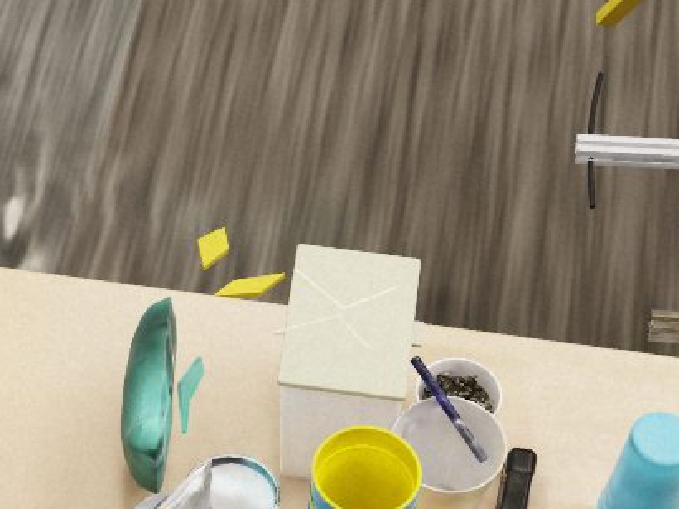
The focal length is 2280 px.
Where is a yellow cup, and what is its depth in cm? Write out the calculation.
Location: (350, 461)
Opposite edges: (311, 472), (421, 472)
Size in pixels = 421 − 311 = 110 px
Real size ≈ 8.9 cm
Distance from the camera = focal length × real size / size in pixels = 2280 × 8.9 / 110 = 184.5 cm
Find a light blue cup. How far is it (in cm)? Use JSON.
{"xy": [661, 450], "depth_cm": 187.1}
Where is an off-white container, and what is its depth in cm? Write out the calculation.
Location: (355, 383)
Opposite edges: (280, 358), (408, 374)
Size in pixels = √((408 − 280)² + (374 − 358)²) = 129 px
Real size ≈ 11.3 cm
Distance from the camera = focal length × real size / size in pixels = 2280 × 11.3 / 129 = 199.7 cm
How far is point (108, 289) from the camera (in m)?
2.23
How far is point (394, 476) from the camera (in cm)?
188.3
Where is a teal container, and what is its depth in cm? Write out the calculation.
Location: (151, 368)
Opposite edges: (141, 488), (153, 303)
Size in pixels = √((153 − 141)² + (488 − 303)²) = 185 px
Real size ≈ 16.9 cm
Distance from the camera = focal length × real size / size in pixels = 2280 × 16.9 / 185 = 208.3 cm
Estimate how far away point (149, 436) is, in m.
1.94
